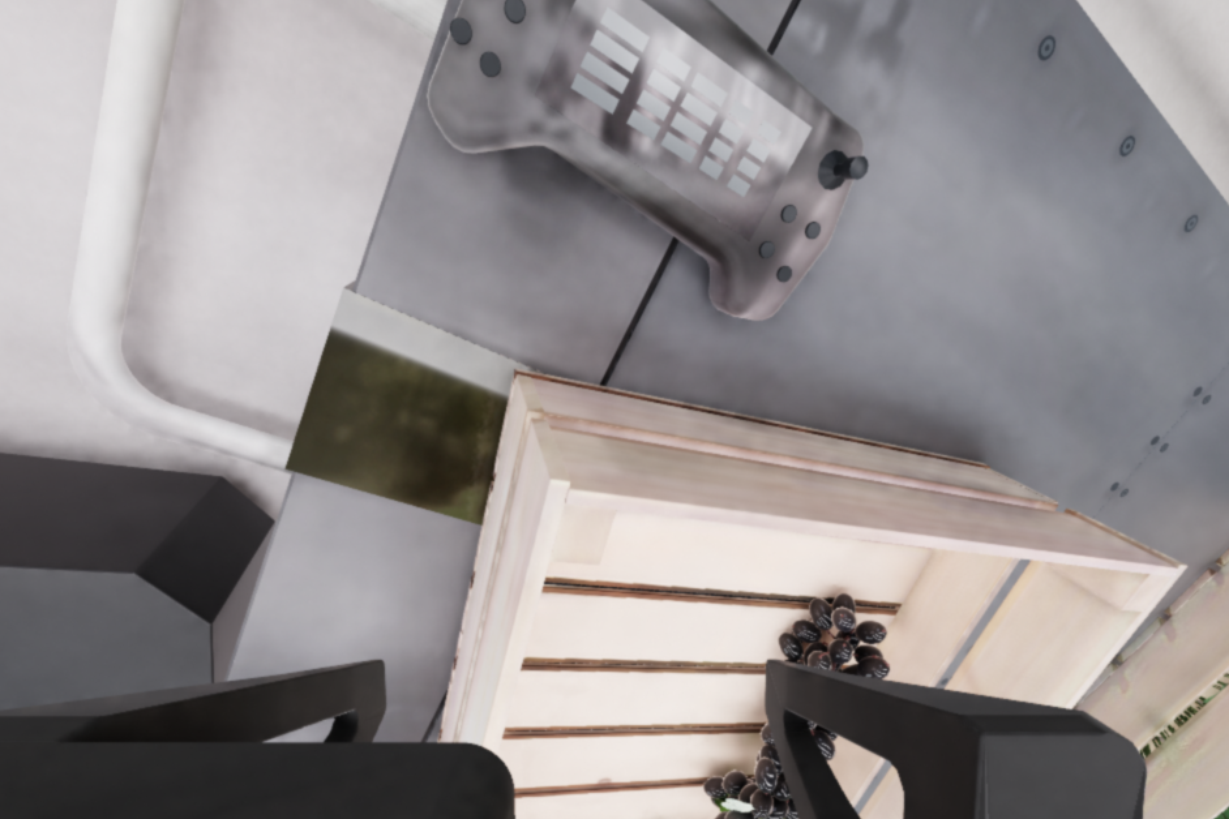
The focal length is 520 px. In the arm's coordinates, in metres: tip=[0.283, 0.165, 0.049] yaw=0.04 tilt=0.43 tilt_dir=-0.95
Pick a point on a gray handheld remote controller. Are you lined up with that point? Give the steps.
Gray handheld remote controller: at (763, 188)
Spot straight below the gripper: (546, 552)
Offset right in the image ≈ 0.129 m
Offset up in the image ≈ 0.121 m
Image right, in the arm's axes = (cos(yaw), sin(yaw)) = (cos(0.04), sin(0.04)) = (0.999, 0.040)
Image up, in the arm's axes = (-sin(yaw), cos(yaw)) = (-0.040, 0.999)
Move = offset right * image right + offset up * image up = 0.129 * (0.999, 0.040) + 0.121 * (-0.040, 0.999) = (0.124, 0.126) m
Goal = tip + move = (0.283, 0.165) + (0.124, 0.126) = (0.407, 0.291) m
Length of the move = sqrt(0.124^2 + 0.126^2) = 0.177 m
Lined up (within 0.02 m)? 0.177 >= 0.02, so no
